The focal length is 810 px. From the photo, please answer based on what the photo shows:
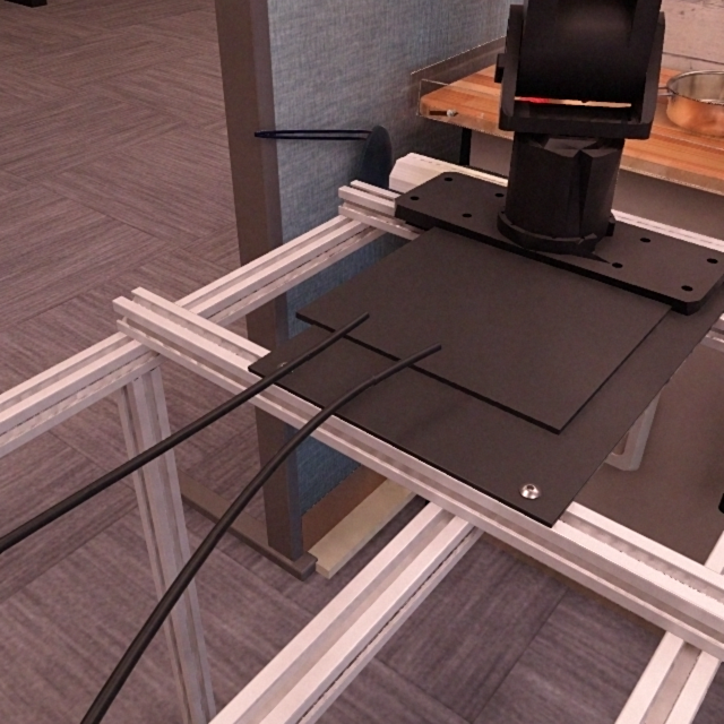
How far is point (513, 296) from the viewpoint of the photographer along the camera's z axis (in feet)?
1.445

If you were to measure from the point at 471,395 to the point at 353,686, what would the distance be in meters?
0.580

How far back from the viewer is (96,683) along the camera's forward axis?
84.9 cm

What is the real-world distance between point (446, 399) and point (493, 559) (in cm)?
67.2

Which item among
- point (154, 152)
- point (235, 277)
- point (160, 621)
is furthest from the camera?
point (154, 152)

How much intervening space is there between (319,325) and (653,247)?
8.18 inches

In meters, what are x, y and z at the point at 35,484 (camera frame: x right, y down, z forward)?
(-0.436, 0.164, 1.086)

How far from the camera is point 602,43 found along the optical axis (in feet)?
1.388

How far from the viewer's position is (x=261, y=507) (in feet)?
3.471

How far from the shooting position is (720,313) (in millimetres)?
434

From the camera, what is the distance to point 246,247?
2.447 feet

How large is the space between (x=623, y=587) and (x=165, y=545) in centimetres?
31.9

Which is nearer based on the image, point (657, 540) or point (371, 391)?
point (371, 391)

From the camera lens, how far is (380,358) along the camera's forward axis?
397mm

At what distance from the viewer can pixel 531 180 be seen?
458 mm

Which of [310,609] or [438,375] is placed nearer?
[438,375]

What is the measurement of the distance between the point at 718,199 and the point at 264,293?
368 mm

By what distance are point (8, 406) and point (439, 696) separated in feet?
1.973

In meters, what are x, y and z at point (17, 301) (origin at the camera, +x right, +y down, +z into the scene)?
(-0.619, -0.109, 1.462)

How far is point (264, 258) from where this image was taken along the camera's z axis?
20.68 inches

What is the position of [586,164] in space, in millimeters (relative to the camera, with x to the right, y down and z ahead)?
(122, -108, 443)

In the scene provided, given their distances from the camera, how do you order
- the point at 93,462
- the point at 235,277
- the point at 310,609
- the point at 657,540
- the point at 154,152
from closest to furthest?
1. the point at 235,277
2. the point at 657,540
3. the point at 310,609
4. the point at 93,462
5. the point at 154,152

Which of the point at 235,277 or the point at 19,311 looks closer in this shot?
the point at 235,277
